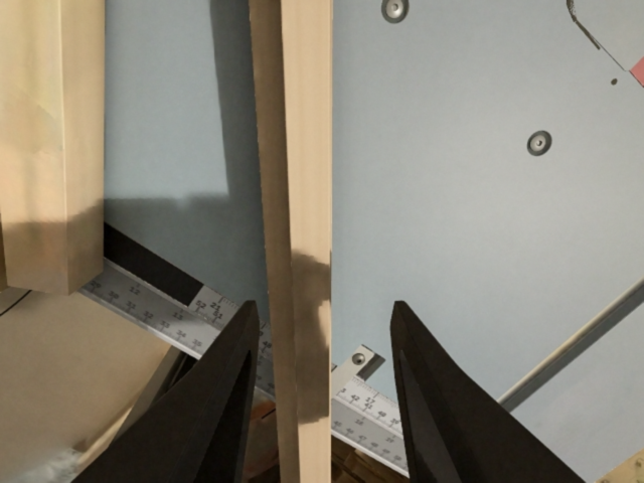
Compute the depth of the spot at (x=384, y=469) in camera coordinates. 101.8 centimeters.
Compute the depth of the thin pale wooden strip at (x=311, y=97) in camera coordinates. 9.4 centimeters.
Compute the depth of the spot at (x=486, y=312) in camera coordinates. 17.4 centimeters.
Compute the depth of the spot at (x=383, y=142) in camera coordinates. 14.4 centimeters.
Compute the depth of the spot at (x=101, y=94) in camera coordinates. 13.3 centimeters.
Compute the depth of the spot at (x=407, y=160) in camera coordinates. 14.7 centimeters.
